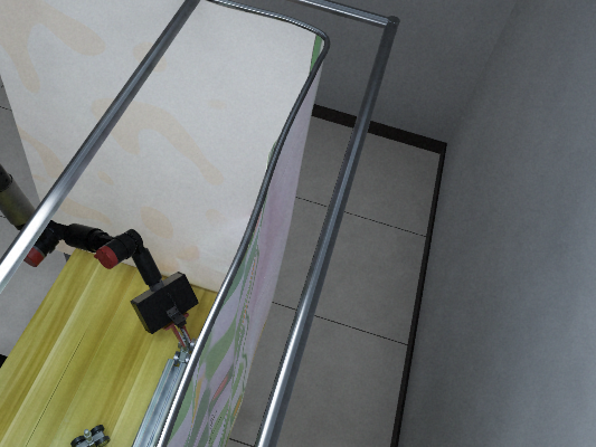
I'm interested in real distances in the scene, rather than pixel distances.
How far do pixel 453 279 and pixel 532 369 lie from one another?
3.002ft

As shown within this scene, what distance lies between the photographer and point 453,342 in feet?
6.190

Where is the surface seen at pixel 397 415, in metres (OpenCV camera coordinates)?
(0.382, 0.736, 2.320)

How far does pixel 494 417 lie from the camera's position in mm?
1355

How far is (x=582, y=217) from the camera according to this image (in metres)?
1.222

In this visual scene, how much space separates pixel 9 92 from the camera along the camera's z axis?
1303mm

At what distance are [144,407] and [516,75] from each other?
165.1 cm

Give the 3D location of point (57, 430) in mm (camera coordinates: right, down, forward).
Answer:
(-574, 496, 1431)

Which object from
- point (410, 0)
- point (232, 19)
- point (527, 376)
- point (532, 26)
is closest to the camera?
point (232, 19)

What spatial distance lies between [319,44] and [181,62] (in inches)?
10.69

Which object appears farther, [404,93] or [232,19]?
[404,93]

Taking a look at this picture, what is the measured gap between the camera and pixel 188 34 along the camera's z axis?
105.3cm

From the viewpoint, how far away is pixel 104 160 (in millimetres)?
1393

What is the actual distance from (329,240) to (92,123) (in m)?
0.799

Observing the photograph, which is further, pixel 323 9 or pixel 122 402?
pixel 122 402

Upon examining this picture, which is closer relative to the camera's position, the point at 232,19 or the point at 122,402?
the point at 232,19

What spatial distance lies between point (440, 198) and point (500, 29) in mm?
800

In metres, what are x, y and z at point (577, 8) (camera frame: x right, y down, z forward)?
(0.772, -0.595, 1.677)

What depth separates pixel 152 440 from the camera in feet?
4.631

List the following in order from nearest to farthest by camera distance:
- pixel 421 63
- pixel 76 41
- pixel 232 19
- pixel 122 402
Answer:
pixel 232 19 < pixel 76 41 < pixel 122 402 < pixel 421 63

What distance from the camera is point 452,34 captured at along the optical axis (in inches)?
107.59

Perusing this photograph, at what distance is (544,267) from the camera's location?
4.395 feet

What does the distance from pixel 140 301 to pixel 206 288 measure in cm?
31.5
